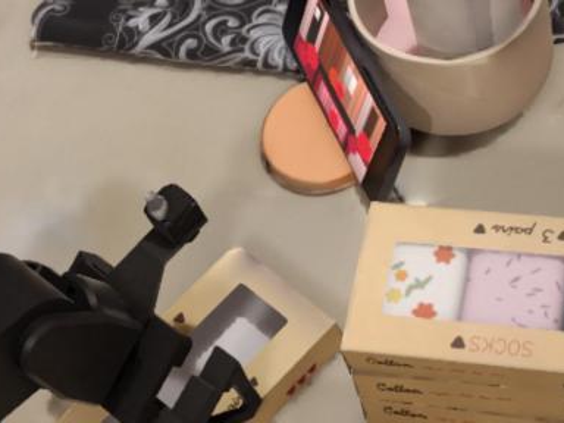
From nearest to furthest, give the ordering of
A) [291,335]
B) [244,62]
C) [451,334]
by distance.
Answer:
[451,334], [291,335], [244,62]

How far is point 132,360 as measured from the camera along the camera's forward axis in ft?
3.56

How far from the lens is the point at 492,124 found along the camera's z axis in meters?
1.26

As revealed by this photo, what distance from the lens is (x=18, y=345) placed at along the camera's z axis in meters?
1.01

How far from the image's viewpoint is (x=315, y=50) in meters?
1.27

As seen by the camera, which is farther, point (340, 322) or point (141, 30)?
point (141, 30)

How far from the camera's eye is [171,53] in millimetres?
1338

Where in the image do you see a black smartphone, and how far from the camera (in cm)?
(342, 78), 123.9 cm

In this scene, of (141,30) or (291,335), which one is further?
(141,30)

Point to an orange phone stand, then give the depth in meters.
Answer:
(294, 152), 1.273 meters

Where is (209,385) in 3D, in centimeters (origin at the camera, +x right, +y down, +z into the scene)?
(-4.4, 10.4, 108.3)

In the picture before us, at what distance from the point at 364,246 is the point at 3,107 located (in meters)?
0.43

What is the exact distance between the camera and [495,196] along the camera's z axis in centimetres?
123.7

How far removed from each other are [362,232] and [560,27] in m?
0.21

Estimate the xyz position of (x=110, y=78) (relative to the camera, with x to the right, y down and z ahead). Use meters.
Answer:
(-0.128, -0.100, 1.354)

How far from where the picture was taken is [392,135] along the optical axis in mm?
1185

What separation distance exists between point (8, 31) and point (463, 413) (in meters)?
0.54

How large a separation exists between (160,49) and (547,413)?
458 mm

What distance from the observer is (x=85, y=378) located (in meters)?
1.05
